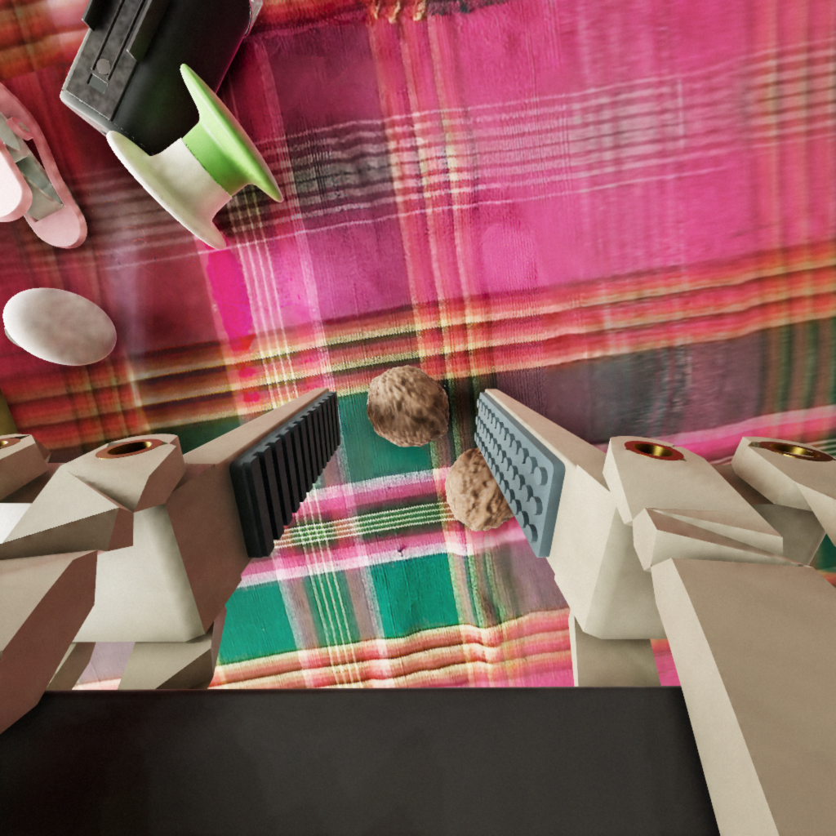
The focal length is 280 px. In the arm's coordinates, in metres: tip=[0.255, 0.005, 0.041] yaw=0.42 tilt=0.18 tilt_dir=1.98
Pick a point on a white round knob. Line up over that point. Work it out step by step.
White round knob: pixel (51, 311)
Spot straight below the gripper: (408, 410)
Gap right in the picture ≈ -0.118 m
Gap up in the picture ≈ 0.035 m
Picture right, in the arm's axes = (cos(yaw), sin(yaw)) = (cos(0.42), sin(0.42)) = (0.913, 0.408)
Picture up, in the arm's axes = (-sin(yaw), cos(yaw)) = (-0.408, 0.913)
Move = gap right × picture right + gap up × picture up = -0.118 × (0.913, 0.408) + 0.035 × (-0.408, 0.913) = (-0.122, -0.016) m
Goal = tip + move = (0.255, 0.005) + (-0.122, -0.016) = (0.133, -0.011) m
Length of the move = √((-0.122)² + (-0.016)²) = 0.123 m
Lined up to begin with (within 0.02 m)? 0.123 ≥ 0.02, so no
